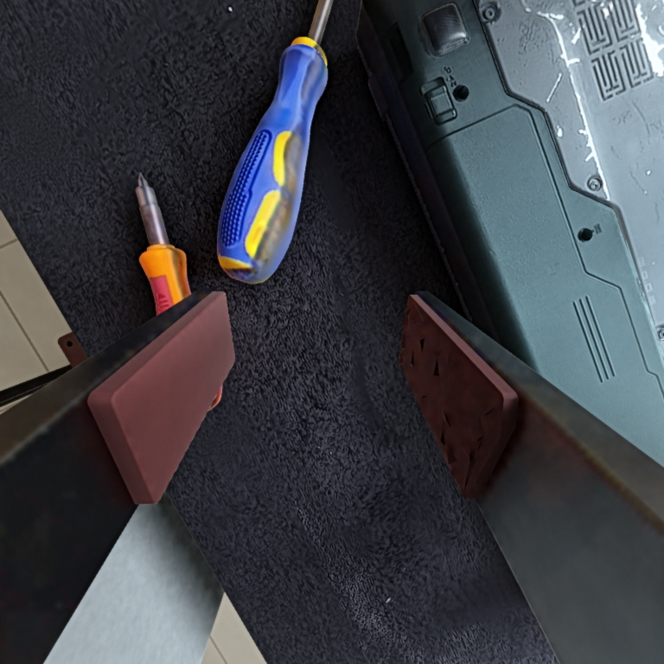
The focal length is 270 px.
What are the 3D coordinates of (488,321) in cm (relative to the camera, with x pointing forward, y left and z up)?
(12.2, -7.1, 0.5)

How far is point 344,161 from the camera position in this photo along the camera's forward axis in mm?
135

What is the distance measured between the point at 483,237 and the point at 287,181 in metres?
0.083

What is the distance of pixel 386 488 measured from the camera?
0.506 feet

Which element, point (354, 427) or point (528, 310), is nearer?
point (528, 310)

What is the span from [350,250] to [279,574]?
0.188 metres

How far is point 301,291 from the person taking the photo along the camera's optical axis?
0.462 feet

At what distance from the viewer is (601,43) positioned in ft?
0.351

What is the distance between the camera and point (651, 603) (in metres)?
0.021

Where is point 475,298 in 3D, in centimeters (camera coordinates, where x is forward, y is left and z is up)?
(12.3, -6.6, 1.5)

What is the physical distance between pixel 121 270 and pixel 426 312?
0.150 meters

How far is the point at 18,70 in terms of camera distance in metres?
0.124

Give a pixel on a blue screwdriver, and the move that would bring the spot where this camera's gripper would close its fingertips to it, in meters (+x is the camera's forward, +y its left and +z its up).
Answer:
(257, 194), offset (0.028, 0.025, 0.053)

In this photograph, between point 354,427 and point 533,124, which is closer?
point 533,124

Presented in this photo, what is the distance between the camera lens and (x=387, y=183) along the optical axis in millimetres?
137

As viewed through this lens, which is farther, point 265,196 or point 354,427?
point 354,427

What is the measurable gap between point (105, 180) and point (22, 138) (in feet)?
0.132

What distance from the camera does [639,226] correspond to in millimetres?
116
